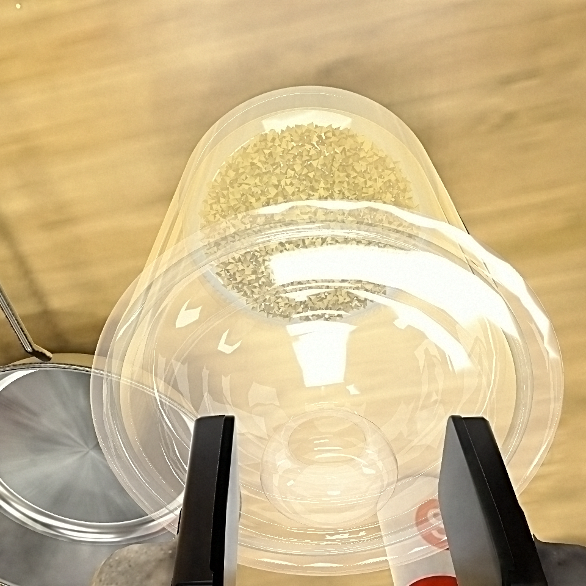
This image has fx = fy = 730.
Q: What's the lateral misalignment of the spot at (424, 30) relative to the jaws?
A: Maybe 1.1 inches to the right.
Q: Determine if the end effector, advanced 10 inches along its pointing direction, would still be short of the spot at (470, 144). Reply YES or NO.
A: NO
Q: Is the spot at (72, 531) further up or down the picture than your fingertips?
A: In the picture, the spot at (72, 531) appears further down.
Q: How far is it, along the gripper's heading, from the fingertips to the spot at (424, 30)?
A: Something like 4.3 inches.
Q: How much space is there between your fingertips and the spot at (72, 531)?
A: Approximately 8.1 inches.
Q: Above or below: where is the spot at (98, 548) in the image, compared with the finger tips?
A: The spot at (98, 548) appears below the finger tips in the image.
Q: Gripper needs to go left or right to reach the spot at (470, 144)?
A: I'm going with right.
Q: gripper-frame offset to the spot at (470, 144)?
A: You'd move 1.8 inches to the right, 0.8 inches up and 4.3 inches forward.
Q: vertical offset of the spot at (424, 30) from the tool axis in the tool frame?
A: Should be 2.1 inches up.
